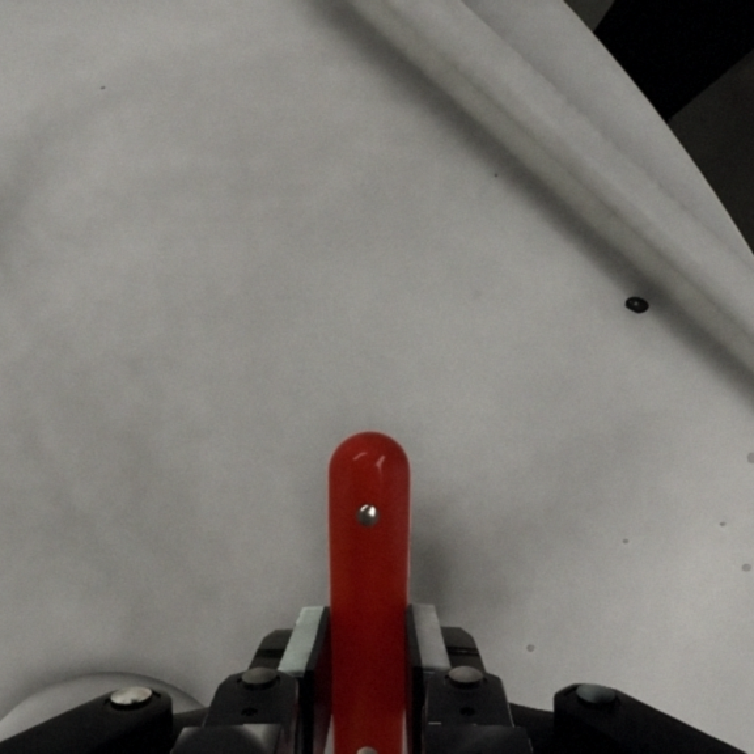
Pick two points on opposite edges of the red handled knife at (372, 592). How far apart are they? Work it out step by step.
True size ≈ 1.6 cm
Edge pixels: (330, 592), (408, 592)
Size in the image = 408 - 330 = 78 px
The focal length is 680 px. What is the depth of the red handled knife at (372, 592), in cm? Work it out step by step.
Depth = focal length * true size / size in the image = 680 * 1.6 / 78 = 13.9 cm
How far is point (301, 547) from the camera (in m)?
0.197
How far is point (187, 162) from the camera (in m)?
0.193
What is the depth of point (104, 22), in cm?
19.2
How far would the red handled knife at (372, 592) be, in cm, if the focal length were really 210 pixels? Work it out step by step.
Depth = focal length * true size / size in the image = 210 * 1.6 / 78 = 4.3 cm
